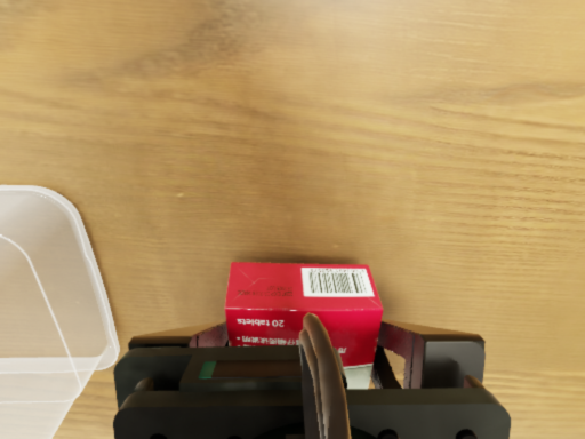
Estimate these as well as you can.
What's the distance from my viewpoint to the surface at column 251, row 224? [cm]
19.8 cm
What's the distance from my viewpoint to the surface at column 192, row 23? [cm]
15.0 cm
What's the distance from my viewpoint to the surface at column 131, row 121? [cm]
17.0 cm
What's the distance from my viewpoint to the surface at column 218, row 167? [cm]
18.2 cm
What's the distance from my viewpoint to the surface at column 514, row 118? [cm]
17.2 cm
